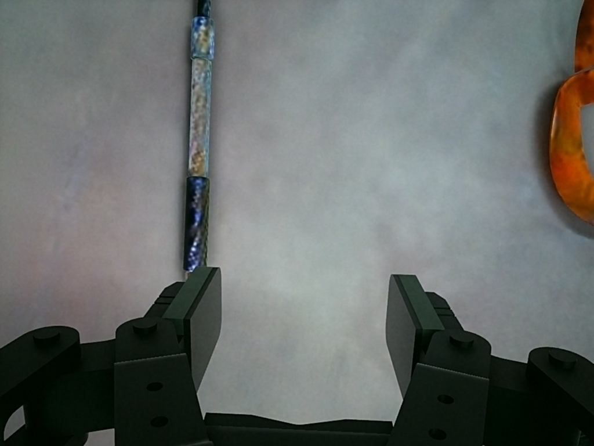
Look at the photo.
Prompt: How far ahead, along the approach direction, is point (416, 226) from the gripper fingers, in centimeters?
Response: About 9.2 centimeters.

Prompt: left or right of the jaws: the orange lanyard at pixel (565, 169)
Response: My answer: right.

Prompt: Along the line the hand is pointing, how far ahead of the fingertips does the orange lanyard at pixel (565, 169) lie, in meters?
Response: It's 0.093 meters.

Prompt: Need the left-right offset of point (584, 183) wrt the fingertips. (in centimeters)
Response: 12.1 centimeters right or so.

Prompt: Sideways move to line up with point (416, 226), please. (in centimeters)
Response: Best guess: 4.9 centimeters right.

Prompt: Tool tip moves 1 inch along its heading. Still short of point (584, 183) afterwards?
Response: Yes.

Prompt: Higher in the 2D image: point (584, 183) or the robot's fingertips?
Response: Point (584, 183) is higher in the 2D image.

